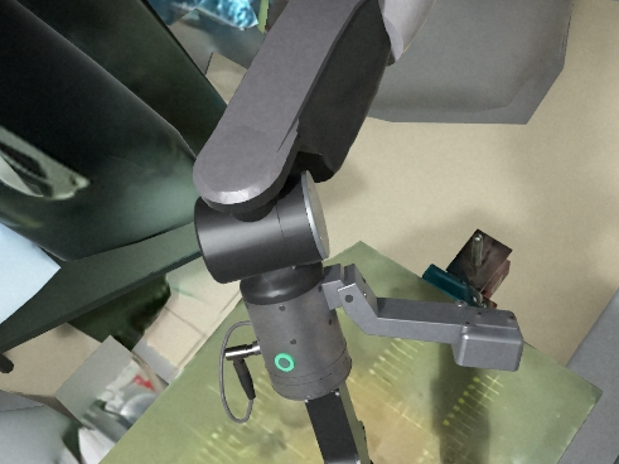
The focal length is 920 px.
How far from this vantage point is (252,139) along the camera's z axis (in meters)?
0.557

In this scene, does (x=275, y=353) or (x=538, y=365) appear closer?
(x=275, y=353)

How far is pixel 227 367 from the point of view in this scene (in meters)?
1.042

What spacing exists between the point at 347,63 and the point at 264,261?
0.465 feet

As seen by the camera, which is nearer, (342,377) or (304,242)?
(304,242)

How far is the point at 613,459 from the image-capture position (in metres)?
1.532

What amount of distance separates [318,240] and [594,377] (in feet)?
3.837

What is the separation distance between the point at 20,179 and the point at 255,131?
0.904m

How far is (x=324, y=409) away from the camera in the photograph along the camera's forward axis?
0.625 meters

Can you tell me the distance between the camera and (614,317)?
164.4 centimetres

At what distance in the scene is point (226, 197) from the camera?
540mm

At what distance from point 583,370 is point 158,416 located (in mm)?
870

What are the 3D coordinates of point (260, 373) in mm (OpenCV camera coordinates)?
(-55, 159, 1033)

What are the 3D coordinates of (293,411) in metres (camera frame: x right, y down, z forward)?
(-0.018, 0.197, 1.008)

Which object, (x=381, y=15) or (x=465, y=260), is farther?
(x=465, y=260)

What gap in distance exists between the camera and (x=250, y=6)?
2.137 meters

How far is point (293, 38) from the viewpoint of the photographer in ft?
1.956
